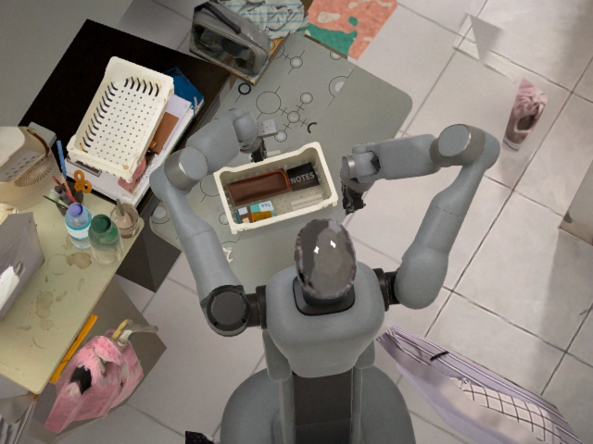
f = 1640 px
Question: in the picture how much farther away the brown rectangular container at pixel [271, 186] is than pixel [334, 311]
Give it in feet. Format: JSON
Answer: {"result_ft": 2.6}

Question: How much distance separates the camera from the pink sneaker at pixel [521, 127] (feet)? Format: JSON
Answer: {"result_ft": 17.4}

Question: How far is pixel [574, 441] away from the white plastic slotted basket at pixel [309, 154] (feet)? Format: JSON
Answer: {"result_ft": 3.9}

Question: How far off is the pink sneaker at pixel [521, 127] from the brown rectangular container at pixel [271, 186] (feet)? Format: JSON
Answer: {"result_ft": 3.8}

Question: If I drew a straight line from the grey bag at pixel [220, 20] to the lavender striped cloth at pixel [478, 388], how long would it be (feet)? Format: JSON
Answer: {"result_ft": 4.3}

